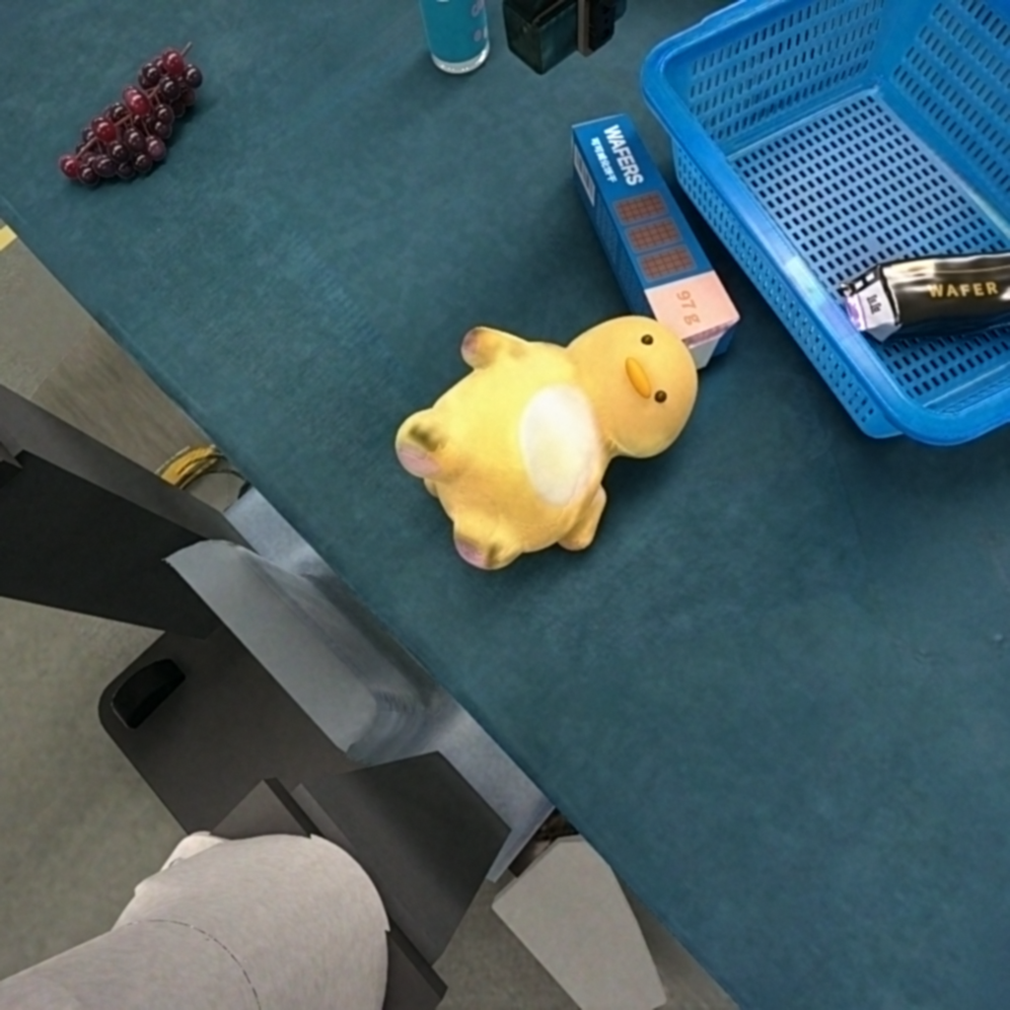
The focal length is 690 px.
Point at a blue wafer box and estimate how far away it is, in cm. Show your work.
Pixel: (667, 289)
Opposite edges: (609, 261), (685, 219)
Apparent span = √((685 − 609)² + (261 − 219)²) = 87 px
Real span ≈ 6.7 cm
Depth = focal length × real span / apparent span = 690 × 6.7 / 87 = 53.1 cm
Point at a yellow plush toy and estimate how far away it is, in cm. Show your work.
Pixel: (570, 409)
Opposite edges: (453, 529), (628, 316)
Apparent span = √((628 − 453)² + (529 − 316)²) = 276 px
Real span ≈ 17.7 cm
Depth = focal length × real span / apparent span = 690 × 17.7 / 276 = 44.2 cm
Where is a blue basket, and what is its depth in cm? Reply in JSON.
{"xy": [948, 414], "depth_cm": 39.1}
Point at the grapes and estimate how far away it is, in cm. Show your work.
Pixel: (178, 93)
Opposite edges: (84, 183), (196, 65)
Apparent span = √((196 − 84)² + (183 − 65)²) = 163 px
Real span ≈ 14.6 cm
Depth = focal length × real span / apparent span = 690 × 14.6 / 163 = 61.8 cm
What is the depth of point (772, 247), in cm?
43.5
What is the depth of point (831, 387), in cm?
49.9
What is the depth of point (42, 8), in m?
0.72
